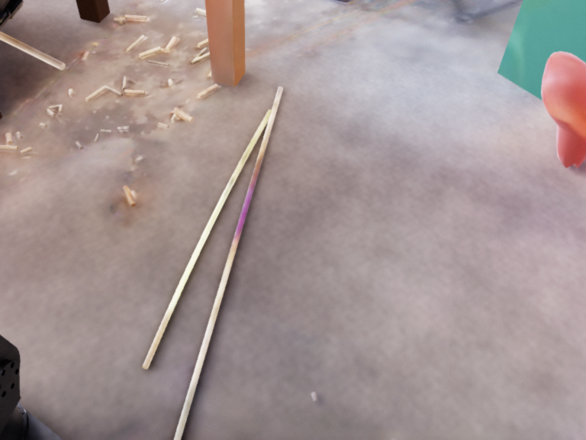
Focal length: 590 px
Operator: What is the distance between the surface at (509, 78) and the thin stick seen at (19, 44), measured point to point?
A. 0.479 metres B. 0.266 metres C. 0.863 metres D. 0.147 metres
Robot: C. 0.863 metres
Operator: Depth estimate for the thin stick seen at (19, 44), please.
A. 0.918 metres B. 0.590 metres C. 0.244 metres D. 0.379 metres
Robot: B. 0.590 metres
Operator: Now find how far the surface at (540, 76) is from the surface at (93, 14).
A. 0.859 metres B. 0.480 metres C. 0.269 metres
Robot: A. 0.859 metres
Operator: Tell me whether the surface at (580, 8) is closer to the camera than the surface at (25, 418).
A. Yes B. No
Robot: B. No
Operator: camera to the surface at (519, 82) distance pls
A. 2.509 metres B. 1.099 metres C. 3.791 metres D. 1.660 metres
Robot: B. 1.099 metres
Operator: Less than 0.78 metres from the camera: is that where the surface at (266, 116) is?
A. Yes B. No
Robot: B. No
Operator: i need the depth for the surface at (509, 78)
A. 1.114 metres B. 1.816 metres
Robot: A. 1.114 metres
